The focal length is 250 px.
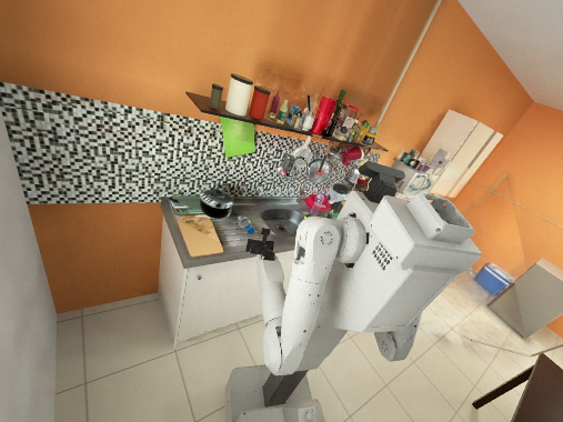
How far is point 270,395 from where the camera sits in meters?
1.351

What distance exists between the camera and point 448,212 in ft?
2.169

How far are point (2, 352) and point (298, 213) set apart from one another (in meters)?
1.679

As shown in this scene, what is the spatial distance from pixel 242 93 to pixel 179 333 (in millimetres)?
1527

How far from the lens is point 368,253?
0.731 m

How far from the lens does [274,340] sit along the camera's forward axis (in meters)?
0.814

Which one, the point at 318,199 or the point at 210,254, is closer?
the point at 210,254

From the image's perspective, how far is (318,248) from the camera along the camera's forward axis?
0.727 metres

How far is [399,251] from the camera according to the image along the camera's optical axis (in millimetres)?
569

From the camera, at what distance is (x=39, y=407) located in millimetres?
1118

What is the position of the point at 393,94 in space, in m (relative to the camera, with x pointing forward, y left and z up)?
(2.070, -0.949, 0.957)

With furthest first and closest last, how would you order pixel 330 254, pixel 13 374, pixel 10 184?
pixel 10 184 > pixel 13 374 > pixel 330 254

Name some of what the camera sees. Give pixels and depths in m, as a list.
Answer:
- white canister (240, 99): 1.310 m
- wooden chopping board (195, 240): 1.457 m
- green tray (182, 203): 1.652 m

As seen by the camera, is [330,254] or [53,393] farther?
[53,393]

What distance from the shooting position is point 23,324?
1058mm

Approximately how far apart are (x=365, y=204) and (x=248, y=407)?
53.47 inches

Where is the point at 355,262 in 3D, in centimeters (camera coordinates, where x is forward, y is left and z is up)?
(78.7, -24.9, -16.8)

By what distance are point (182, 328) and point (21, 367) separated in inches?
31.71
